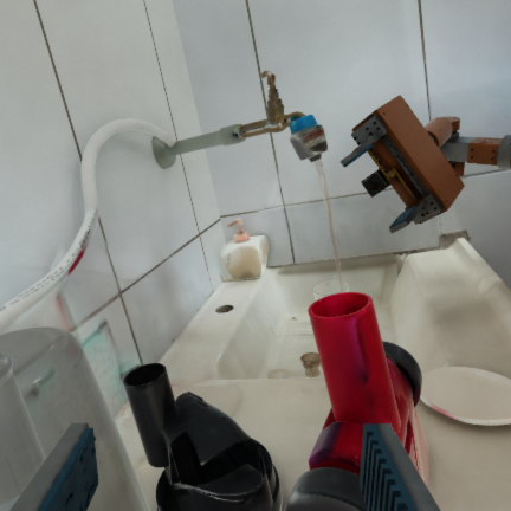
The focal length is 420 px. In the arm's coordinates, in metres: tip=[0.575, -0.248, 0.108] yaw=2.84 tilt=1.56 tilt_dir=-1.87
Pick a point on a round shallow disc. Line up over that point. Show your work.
Round shallow disc: pixel (442, 395)
Spot straight below the gripper: below the picture
Gap right in the picture ~ 0.169 m
Gap up in the picture ~ 0.248 m
Picture right, in the arm's axes = (cos(yaw), sin(yaw)) = (cos(2.84), sin(2.84)) = (-0.955, 0.297)
Picture up, in the arm's axes = (-sin(yaw), cos(yaw)) = (-0.297, -0.955)
Move = gap right * picture right + gap up * picture up = 0.169 * (-0.955, 0.297) + 0.248 * (-0.297, -0.955) = (-0.235, -0.187) m
New position = tip + move = (0.575, -0.248) + (-0.235, -0.187) = (0.340, -0.435) m
Distance to move = sqrt((-0.235)**2 + (-0.187)**2) = 0.300 m
Lined up before the move (within 0.02 m)? 0.300 >= 0.02, so no
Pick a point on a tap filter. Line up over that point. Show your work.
Tap filter: pixel (306, 146)
Spot straight below the gripper: below the picture
Gap right in the picture ~ 0.100 m
Gap up in the picture ~ 0.428 m
Picture right, in the arm's axes = (cos(yaw), sin(yaw)) = (cos(2.84), sin(2.84)) = (-0.955, 0.297)
Picture up, in the arm's axes = (-sin(yaw), cos(yaw)) = (-0.297, -0.955)
Move = gap right * picture right + gap up * picture up = 0.100 * (-0.955, 0.297) + 0.428 * (-0.297, -0.955) = (-0.223, -0.379) m
New position = tip + move = (0.575, -0.248) + (-0.223, -0.379) = (0.352, -0.627) m
Distance to move = sqrt((-0.223)**2 + (-0.379)**2) = 0.440 m
Lined up before the move (within 0.02 m)? 0.440 >= 0.02, so no
